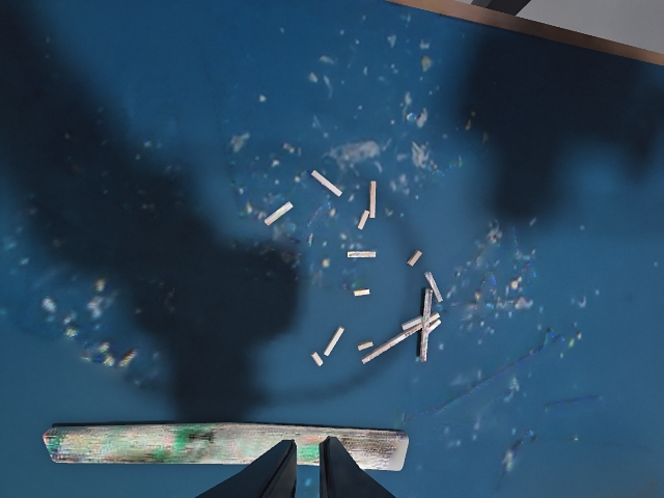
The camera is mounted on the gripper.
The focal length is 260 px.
Quick check: how far is the long stick at 424,331 from the spot at pixel 97,78?
Answer: Estimated: 27.8 cm.
What's the range from the camera to the long stick at 424,331?
Answer: Approximately 19.3 cm.
Find the depth of the spot at pixel 97,78.
Answer: About 16.1 cm.
